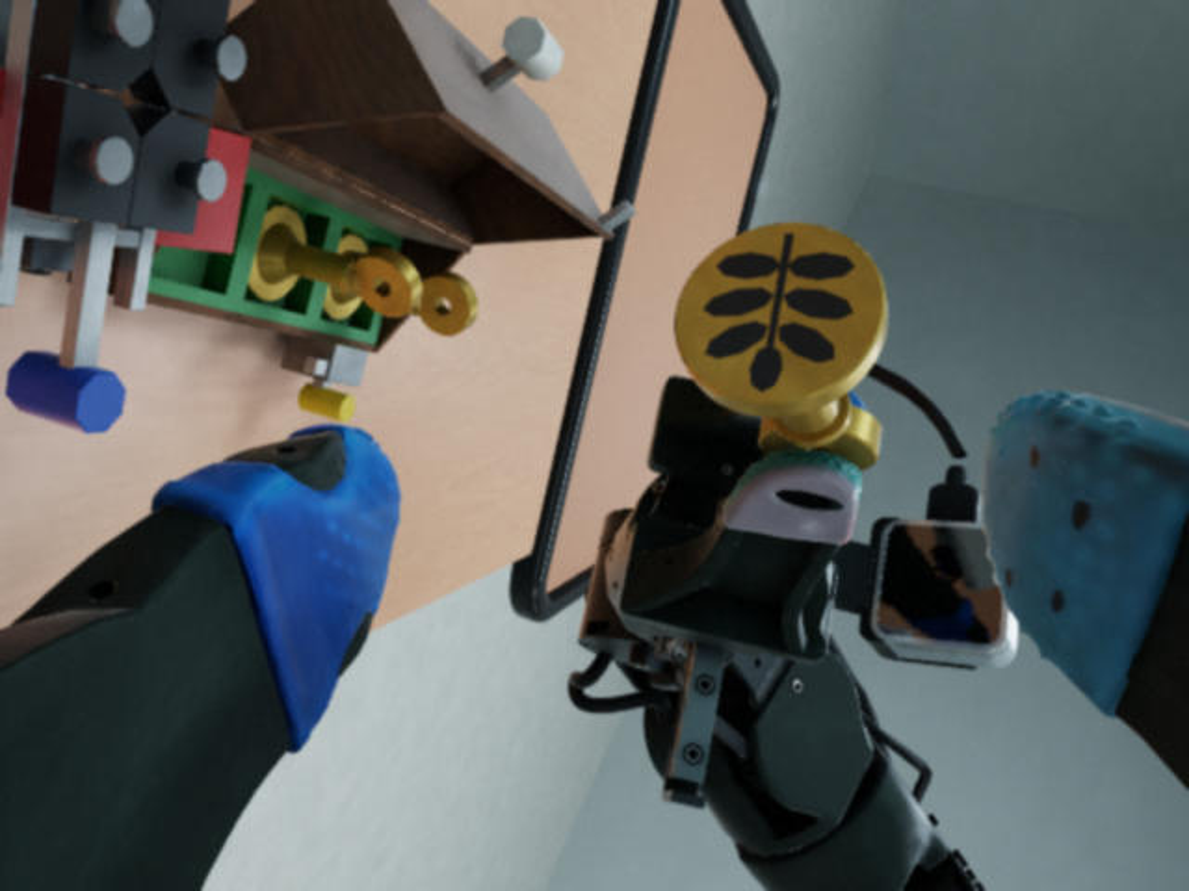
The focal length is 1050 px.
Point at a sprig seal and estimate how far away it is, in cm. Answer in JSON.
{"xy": [753, 333], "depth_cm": 19.8}
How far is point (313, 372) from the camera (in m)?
0.451
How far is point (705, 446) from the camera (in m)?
0.317
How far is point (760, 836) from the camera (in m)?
0.437
